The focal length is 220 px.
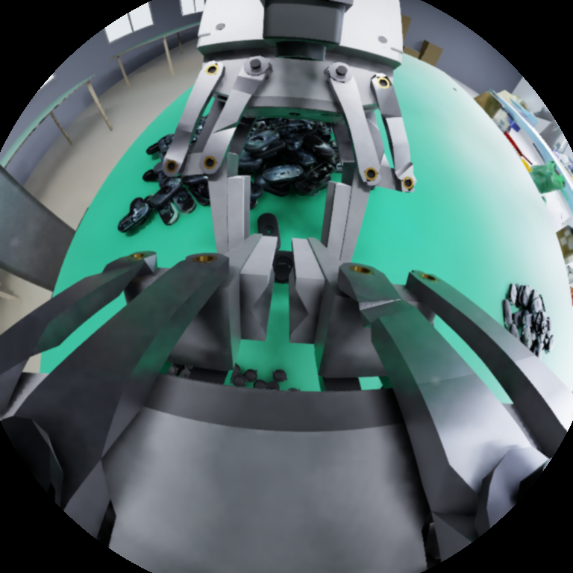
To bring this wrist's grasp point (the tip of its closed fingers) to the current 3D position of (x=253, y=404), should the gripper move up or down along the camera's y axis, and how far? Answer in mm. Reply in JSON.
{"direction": "down", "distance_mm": 26}

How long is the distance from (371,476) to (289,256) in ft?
0.415

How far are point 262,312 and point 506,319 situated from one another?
34.3 centimetres

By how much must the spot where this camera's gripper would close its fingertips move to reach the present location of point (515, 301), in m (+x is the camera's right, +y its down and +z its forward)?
(0.344, 0.036, 0.088)

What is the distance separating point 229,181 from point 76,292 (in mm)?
81

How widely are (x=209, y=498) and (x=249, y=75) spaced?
0.114m

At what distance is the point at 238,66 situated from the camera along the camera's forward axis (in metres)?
0.059

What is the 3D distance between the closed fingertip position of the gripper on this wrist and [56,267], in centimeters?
48.2

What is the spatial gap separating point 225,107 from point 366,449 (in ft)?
0.353

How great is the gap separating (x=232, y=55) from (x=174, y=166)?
60 mm

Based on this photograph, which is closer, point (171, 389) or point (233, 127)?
point (171, 389)

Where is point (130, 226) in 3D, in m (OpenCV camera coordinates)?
(-0.172, -0.066, 0.192)

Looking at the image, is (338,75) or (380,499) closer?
(380,499)

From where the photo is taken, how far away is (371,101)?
0.067 metres

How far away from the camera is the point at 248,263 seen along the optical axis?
0.063m

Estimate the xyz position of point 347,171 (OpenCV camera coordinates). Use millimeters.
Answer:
(30, -57, 96)

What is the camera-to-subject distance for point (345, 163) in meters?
0.098

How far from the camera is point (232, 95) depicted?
0.064m

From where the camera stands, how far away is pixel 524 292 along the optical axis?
19.3cm

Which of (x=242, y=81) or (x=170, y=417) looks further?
(x=242, y=81)

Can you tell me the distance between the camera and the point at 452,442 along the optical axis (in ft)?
0.033

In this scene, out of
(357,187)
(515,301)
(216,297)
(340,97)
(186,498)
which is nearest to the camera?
(186,498)

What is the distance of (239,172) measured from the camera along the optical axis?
23.1 cm

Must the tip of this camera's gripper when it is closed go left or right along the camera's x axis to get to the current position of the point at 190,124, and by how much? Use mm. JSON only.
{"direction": "left", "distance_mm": 40}

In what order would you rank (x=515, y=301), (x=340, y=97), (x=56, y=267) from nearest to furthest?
(x=340, y=97)
(x=515, y=301)
(x=56, y=267)

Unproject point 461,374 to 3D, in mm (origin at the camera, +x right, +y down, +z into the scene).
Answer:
(19, 9, 17)

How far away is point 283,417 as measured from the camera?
0.018 meters
